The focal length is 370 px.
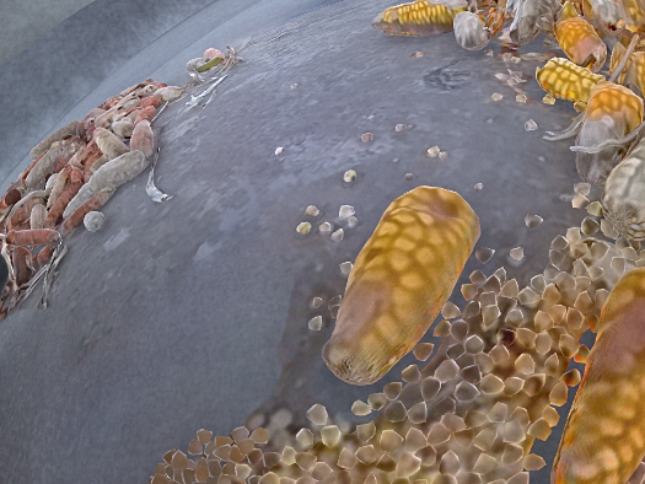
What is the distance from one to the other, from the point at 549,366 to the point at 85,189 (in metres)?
0.483

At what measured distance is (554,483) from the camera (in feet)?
0.217

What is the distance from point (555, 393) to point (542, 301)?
0.037 m

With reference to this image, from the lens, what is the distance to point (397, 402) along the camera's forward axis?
112 millimetres

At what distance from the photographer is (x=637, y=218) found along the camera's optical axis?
96 mm

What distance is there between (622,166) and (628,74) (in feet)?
0.318

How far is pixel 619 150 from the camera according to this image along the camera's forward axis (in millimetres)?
121

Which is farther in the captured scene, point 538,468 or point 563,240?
point 563,240

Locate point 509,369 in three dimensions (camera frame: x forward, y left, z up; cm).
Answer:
(10.6, -6.3, -4.2)

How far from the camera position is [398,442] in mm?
102

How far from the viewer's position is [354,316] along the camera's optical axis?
11.2cm

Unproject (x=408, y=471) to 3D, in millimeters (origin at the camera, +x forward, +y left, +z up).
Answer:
(93, -27, -69)

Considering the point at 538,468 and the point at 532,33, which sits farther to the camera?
the point at 532,33

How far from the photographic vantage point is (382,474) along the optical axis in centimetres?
10.0

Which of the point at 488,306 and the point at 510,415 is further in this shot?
the point at 488,306

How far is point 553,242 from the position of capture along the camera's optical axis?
0.128m

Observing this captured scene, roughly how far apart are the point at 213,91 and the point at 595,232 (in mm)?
449
